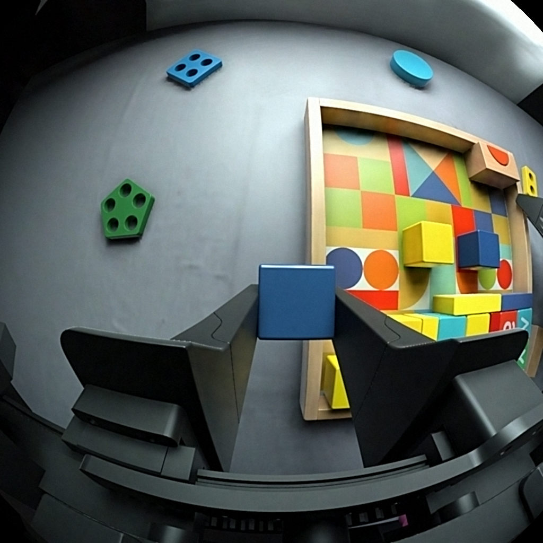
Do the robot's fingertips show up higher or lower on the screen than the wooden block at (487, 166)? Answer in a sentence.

In the picture, the robot's fingertips appear lower than the wooden block at (487, 166).

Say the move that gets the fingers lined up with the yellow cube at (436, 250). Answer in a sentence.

Centering the claw on the yellow cube at (436, 250) means moving it 10.4 cm to the right and 0.9 cm up.

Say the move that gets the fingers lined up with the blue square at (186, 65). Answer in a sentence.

Centering the claw on the blue square at (186, 65) means moving it 9.7 cm to the left and 17.2 cm up.

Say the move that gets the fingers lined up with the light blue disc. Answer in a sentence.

Centering the claw on the light blue disc means moving it 15.3 cm to the right and 17.5 cm up.

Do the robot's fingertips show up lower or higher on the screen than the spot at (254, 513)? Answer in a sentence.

The robot's fingertips are higher in the picture.

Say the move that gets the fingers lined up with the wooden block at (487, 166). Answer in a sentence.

Centering the claw on the wooden block at (487, 166) means moving it 18.2 cm to the right and 7.8 cm up.

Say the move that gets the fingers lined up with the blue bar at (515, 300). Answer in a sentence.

Centering the claw on the blue bar at (515, 300) means moving it 20.4 cm to the right and 2.7 cm down.

